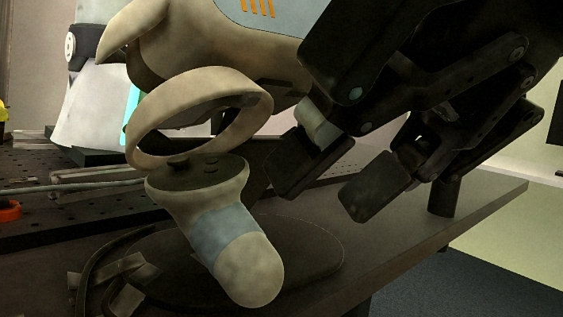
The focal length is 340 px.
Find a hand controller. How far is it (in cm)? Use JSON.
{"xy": [197, 208], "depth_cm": 18.9}
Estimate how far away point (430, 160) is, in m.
0.164
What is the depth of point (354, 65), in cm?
9.9
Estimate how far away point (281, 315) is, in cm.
20.9
